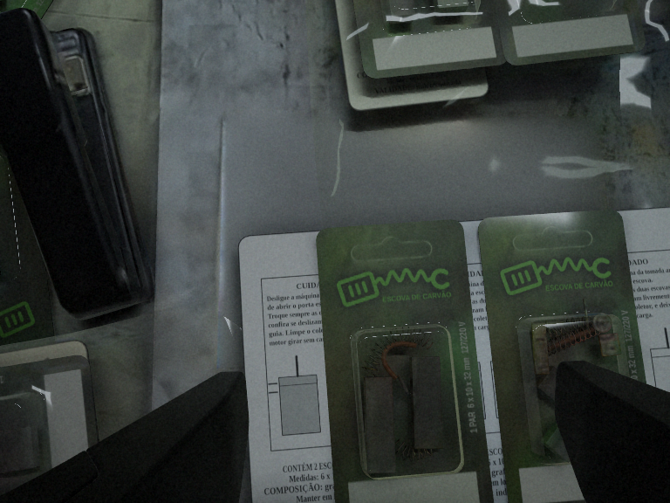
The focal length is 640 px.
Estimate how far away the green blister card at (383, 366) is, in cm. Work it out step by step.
True size ~ 5.5 cm
Opposite edges: (325, 371), (477, 360)
Size in the image = sqrt((477 - 325)**2 + (371 - 360)**2) = 152 px
Depth = focal length * true size / size in the image = 640 * 5.5 / 152 = 23.2 cm
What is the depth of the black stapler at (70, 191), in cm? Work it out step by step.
True size ~ 10.5 cm
Opposite edges: (21, 7), (103, 314)
Size in the image = sqrt((103 - 21)**2 + (314 - 7)**2) = 318 px
Depth = focal length * true size / size in the image = 640 * 10.5 / 318 = 21.1 cm
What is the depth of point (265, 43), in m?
0.264
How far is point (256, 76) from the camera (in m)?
0.262
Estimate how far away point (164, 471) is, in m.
0.069
